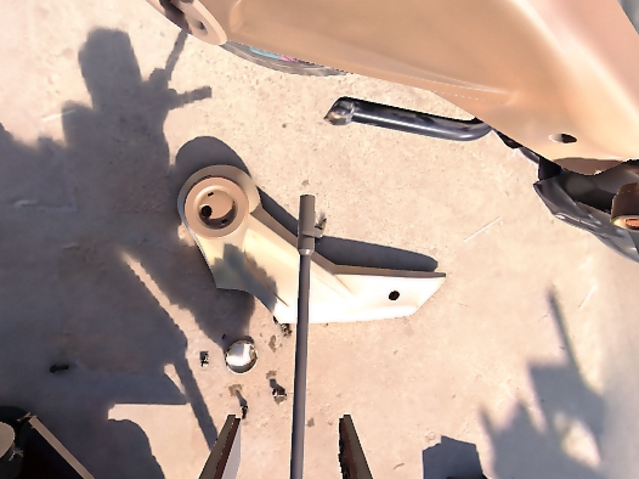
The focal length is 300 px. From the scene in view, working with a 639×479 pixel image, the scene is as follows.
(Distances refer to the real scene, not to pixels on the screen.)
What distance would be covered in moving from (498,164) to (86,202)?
2.131 ft

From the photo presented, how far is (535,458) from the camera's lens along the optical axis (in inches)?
25.27

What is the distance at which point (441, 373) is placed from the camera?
1.869ft

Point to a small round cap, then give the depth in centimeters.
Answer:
(239, 353), 47.6 centimeters

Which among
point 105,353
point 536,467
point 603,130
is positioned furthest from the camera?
point 536,467

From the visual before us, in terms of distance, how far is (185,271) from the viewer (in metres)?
0.439

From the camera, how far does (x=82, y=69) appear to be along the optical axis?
34.6 centimetres

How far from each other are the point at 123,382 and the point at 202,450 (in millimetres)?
156

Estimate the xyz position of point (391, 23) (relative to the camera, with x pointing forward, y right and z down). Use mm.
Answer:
(146, 37, -115)

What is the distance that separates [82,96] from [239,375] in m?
0.453

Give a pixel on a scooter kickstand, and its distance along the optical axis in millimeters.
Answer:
[362, 108], 275 millimeters

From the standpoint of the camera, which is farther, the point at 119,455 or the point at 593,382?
the point at 593,382

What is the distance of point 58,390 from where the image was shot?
423 millimetres

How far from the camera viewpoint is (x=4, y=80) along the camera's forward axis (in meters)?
0.327

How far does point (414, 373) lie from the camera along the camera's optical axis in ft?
1.830

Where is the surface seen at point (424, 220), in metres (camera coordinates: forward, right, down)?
(0.516, 0.171, -0.039)

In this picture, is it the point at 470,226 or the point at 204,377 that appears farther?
the point at 470,226

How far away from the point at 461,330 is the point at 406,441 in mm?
206

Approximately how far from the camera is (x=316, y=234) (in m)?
0.470
